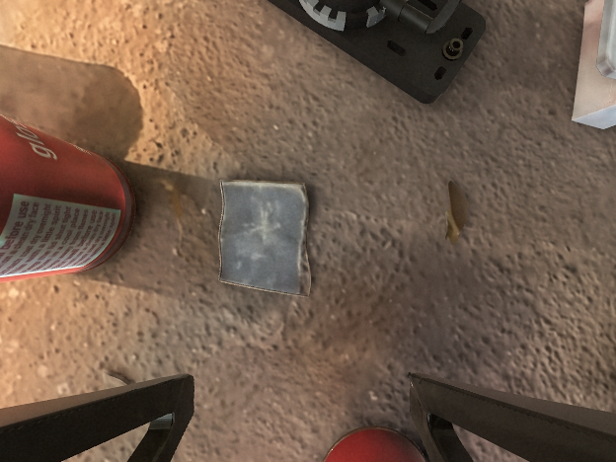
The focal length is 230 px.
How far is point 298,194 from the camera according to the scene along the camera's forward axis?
0.165 meters

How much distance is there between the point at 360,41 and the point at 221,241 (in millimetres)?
170

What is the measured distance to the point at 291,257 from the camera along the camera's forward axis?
16.6 centimetres

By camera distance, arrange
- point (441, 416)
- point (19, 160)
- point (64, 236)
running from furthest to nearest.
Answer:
1. point (64, 236)
2. point (19, 160)
3. point (441, 416)

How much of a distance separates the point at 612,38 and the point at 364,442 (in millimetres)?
297

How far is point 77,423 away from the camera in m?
0.041

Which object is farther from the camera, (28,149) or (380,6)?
(380,6)

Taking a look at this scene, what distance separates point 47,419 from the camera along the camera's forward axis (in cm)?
3.7

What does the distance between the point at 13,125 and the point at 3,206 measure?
4.4 centimetres

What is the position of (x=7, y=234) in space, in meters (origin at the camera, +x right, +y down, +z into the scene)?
(-0.128, 0.001, 0.099)

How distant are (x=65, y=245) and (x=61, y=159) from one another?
0.046 meters

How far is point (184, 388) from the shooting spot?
0.075 m

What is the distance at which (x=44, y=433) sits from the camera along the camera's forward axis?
0.037 meters

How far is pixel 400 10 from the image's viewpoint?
5.95 inches

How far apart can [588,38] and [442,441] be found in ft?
0.947

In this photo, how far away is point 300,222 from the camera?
16.7 cm

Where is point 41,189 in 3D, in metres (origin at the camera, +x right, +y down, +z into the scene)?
(-0.124, -0.020, 0.108)

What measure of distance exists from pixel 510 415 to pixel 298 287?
13.1cm

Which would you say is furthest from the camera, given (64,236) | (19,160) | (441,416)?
(64,236)

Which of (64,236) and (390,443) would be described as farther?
(390,443)

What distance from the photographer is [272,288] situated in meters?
0.166

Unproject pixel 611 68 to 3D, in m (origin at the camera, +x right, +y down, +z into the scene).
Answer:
(0.186, -0.100, 0.144)

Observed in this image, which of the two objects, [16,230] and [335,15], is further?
[335,15]
